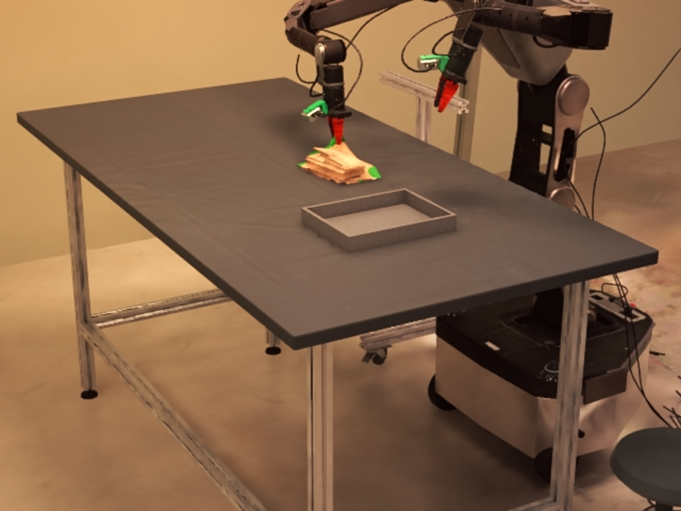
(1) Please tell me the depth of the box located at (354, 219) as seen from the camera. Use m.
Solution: I'd say 2.95 meters.
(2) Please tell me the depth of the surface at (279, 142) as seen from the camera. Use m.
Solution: I'd say 3.54 meters.
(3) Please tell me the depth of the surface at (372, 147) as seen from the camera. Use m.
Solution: I'd say 3.50 meters.
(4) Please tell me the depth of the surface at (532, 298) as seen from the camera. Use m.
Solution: I'd say 4.00 meters.
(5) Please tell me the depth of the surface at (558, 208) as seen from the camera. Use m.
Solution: I'd say 3.04 meters.
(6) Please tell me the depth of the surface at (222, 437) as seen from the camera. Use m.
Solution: I'd say 3.88 meters.
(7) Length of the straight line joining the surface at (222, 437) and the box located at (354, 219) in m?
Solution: Close to 1.18 meters.
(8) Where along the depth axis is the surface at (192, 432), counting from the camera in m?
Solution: The surface at (192, 432) sits about 3.36 meters away.
